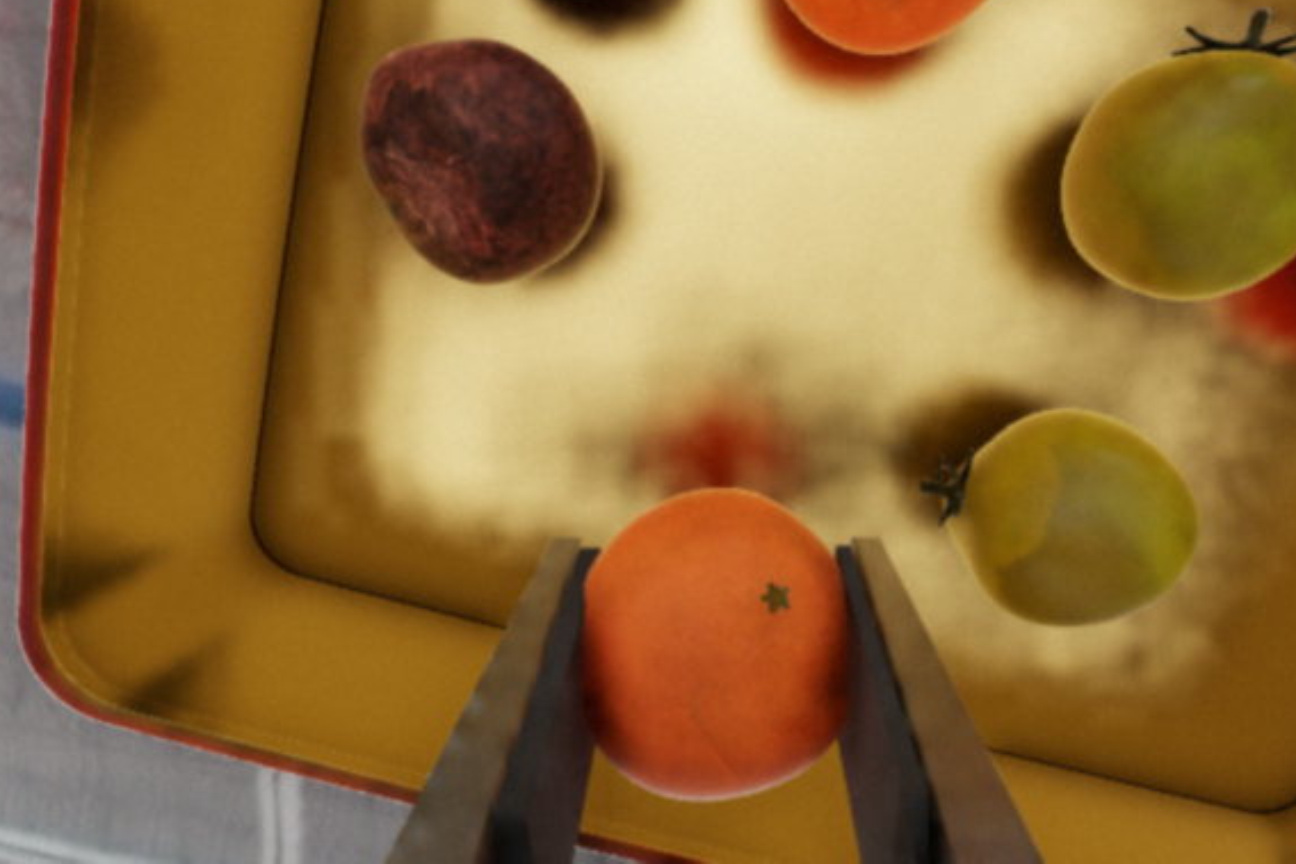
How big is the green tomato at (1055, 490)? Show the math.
Real size ≈ 3.4 cm
Edges: (1020, 419), (1120, 619)
Size in pixels = √((1120 - 1020)² + (619 - 419)²) = 224 px
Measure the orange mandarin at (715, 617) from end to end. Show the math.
Real size ≈ 3.7 cm
Edges: (715, 488), (715, 799)
Size in pixels = 799 - 488 = 311 px
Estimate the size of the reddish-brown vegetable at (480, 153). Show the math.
Real size ≈ 3.4 cm
Edges: (381, 204), (579, 104)
Size in pixels = √((579 - 381)² + (204 - 104)²) = 222 px
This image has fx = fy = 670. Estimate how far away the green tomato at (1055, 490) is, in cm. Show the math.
Depth = focal length × real size / size in pixels = 670 × 3.4 / 224 = 10.2 cm
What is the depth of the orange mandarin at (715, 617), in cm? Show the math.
Depth = focal length × real size / size in pixels = 670 × 3.7 / 311 = 8.0 cm
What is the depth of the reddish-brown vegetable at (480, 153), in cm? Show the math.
Depth = focal length × real size / size in pixels = 670 × 3.4 / 222 = 10.3 cm
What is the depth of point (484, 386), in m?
0.132
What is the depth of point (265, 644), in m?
0.117
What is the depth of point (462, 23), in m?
0.119
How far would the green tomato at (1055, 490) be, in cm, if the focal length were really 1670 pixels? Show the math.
Depth = focal length × real size / size in pixels = 1670 × 3.4 / 224 = 25.3 cm
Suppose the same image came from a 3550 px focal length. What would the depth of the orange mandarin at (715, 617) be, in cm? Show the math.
Depth = focal length × real size / size in pixels = 3550 × 3.7 / 311 = 42.2 cm
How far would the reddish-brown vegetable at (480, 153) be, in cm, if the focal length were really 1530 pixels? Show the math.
Depth = focal length × real size / size in pixels = 1530 × 3.4 / 222 = 23.4 cm
